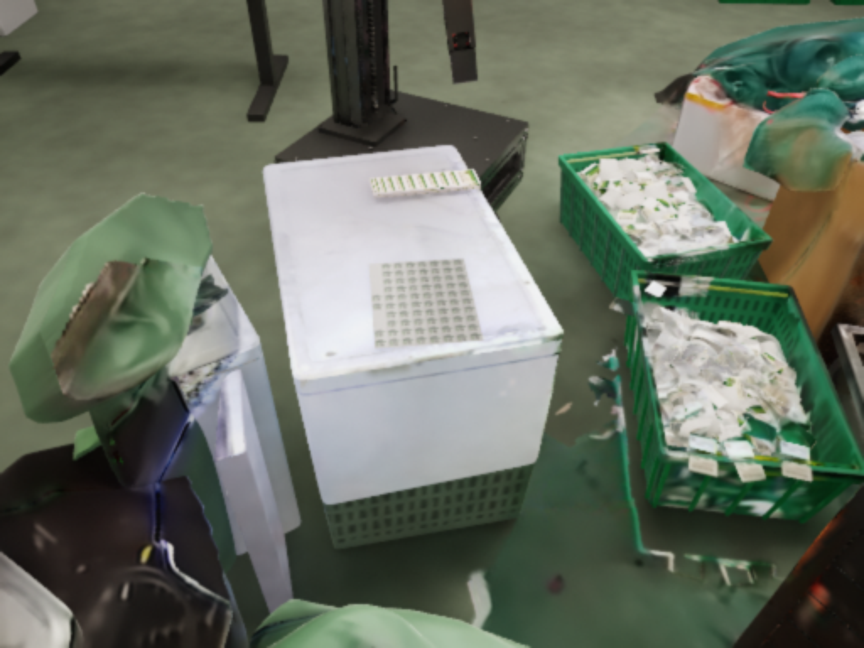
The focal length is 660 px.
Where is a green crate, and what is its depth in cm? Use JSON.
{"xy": [738, 485], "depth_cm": 133.0}
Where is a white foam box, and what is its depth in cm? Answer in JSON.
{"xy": [345, 410], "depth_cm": 93.2}
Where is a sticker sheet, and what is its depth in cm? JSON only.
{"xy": [439, 306], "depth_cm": 97.7}
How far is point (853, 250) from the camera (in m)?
1.530
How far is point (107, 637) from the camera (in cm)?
79.2
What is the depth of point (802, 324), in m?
1.543
